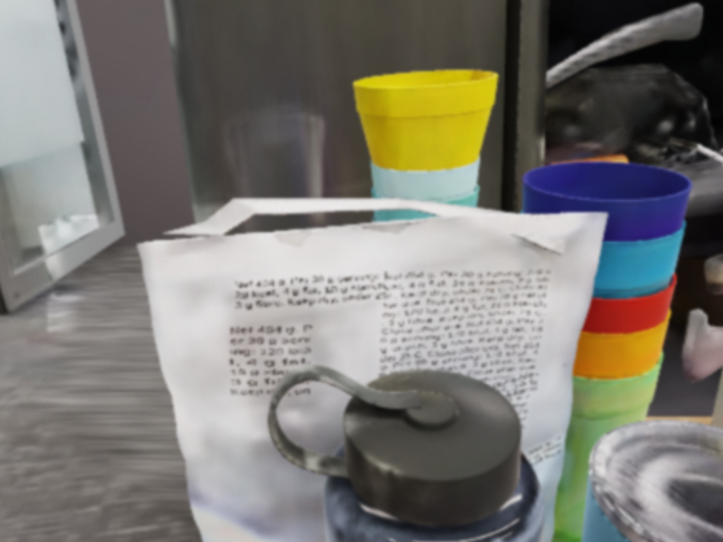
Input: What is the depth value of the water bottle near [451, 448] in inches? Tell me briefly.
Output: 8.8in or so.
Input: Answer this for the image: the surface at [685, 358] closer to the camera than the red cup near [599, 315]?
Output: Nope
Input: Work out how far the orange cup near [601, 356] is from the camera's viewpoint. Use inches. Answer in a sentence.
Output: It's roughly 14.2in from the lens.
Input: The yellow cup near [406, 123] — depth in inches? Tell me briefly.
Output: 13.6in or so.
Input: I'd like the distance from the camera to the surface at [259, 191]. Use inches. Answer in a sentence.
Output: It's roughly 27.9in from the lens.
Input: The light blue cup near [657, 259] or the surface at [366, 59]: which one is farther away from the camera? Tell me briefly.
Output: the surface at [366, 59]
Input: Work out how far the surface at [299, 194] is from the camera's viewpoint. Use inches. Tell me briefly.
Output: Roughly 28.5in from the viewpoint.
